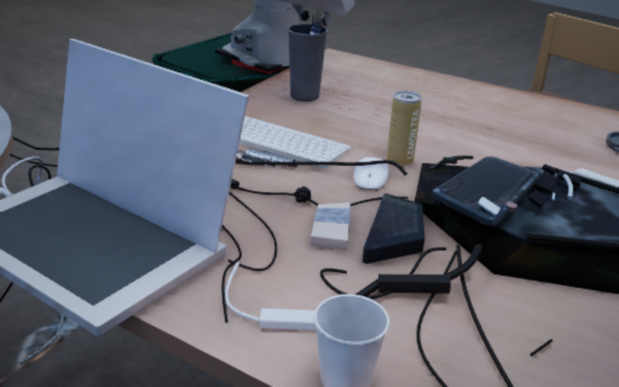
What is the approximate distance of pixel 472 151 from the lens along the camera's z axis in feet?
4.446

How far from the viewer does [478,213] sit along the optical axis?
3.318ft

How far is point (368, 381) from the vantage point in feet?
2.499

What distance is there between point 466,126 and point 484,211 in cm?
49.0

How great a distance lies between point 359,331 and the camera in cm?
79.3

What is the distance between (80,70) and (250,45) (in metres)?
0.737

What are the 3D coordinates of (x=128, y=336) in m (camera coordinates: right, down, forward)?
(-0.512, 0.406, 1.921)

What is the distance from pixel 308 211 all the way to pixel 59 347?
1.090 m

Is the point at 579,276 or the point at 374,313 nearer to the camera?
the point at 374,313

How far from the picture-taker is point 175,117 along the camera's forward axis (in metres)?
0.958

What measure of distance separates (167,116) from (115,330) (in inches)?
45.31

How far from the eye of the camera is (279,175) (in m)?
1.227

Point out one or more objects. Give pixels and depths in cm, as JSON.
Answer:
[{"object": "laptop", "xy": [150, 140], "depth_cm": 99.8}, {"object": "black block", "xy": [401, 234], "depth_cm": 102.3}, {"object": "yellow can", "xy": [408, 119], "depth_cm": 123.2}, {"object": "white cup", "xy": [345, 348], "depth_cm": 71.7}, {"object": "dark gray cup", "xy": [304, 87], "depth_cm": 152.4}, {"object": "small white box", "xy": [333, 227], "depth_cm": 104.4}]

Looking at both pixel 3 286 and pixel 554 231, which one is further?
pixel 3 286

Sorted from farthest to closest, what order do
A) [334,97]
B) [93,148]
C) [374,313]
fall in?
[334,97] → [93,148] → [374,313]

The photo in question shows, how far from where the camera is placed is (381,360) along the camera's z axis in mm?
819

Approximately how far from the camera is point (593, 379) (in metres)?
0.809

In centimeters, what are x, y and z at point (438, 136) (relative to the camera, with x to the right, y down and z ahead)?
(26.9, -12.0, 141.5)
